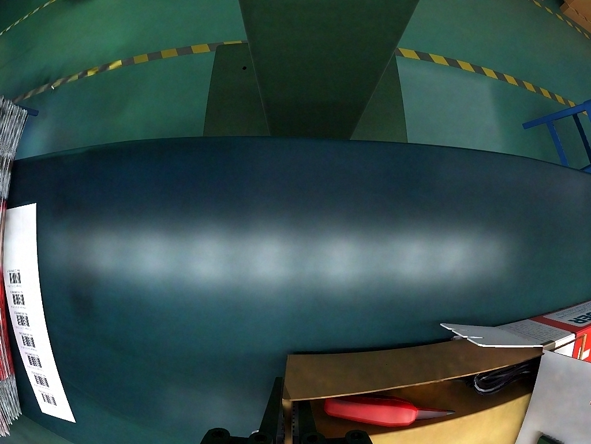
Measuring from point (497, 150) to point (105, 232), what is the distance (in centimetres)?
140.6

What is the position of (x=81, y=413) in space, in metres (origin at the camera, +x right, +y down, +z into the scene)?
(-0.241, 0.215, 0.196)

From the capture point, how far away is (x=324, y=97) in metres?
0.316

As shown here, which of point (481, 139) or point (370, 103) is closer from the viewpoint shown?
point (370, 103)

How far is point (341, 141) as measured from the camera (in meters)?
0.220

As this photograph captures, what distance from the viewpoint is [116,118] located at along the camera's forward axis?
1.028 m

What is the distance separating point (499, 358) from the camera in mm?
146

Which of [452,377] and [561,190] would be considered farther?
[561,190]

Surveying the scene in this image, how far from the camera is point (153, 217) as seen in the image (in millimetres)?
214

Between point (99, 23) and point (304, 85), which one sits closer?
point (304, 85)

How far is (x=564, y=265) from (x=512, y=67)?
5.099 feet

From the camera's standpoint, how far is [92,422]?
195mm

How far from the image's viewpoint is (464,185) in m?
0.217

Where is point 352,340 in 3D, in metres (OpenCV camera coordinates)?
(0.046, 0.095, 0.207)

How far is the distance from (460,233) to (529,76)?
1.715 meters

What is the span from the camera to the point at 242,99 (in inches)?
27.13

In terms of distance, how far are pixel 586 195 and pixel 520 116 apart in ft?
4.089
